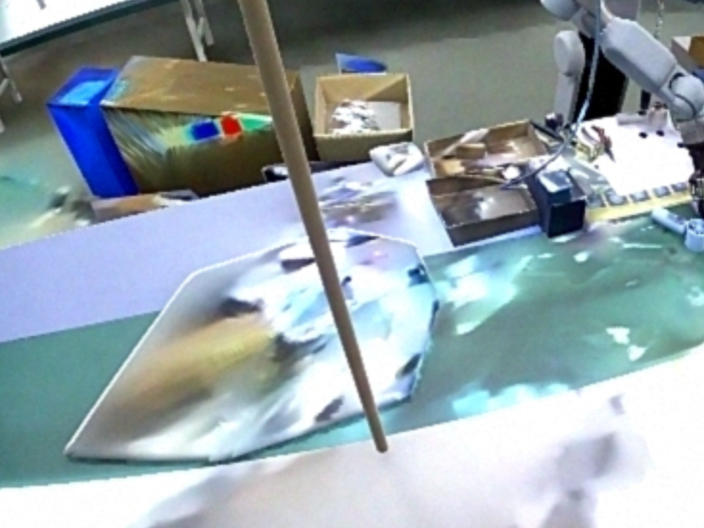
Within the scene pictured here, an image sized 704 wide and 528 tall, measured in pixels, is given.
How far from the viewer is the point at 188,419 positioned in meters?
1.149

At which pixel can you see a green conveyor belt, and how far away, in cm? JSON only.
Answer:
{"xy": [633, 302], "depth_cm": 118.7}

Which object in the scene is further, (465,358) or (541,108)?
(541,108)

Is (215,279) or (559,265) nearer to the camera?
(559,265)

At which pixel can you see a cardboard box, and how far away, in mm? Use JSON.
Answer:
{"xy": [486, 208], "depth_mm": 1438}

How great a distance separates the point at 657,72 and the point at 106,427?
139.3cm

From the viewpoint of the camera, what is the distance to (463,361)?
3.848ft

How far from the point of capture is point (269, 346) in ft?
4.050

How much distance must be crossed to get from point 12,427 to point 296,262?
777 mm

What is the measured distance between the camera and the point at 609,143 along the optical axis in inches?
59.47

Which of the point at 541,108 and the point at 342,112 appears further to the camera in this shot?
the point at 541,108

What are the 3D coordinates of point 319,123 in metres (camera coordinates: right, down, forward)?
(-0.116, -0.486, 2.085)

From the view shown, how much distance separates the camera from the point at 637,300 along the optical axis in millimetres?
1188

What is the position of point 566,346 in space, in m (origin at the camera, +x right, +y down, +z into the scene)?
(0.423, 0.166, 1.150)

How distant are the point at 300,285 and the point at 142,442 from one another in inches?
18.80

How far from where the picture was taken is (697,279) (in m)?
1.191

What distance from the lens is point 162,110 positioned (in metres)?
2.312

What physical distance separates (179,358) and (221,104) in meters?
1.293

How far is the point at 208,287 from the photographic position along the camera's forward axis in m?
1.383
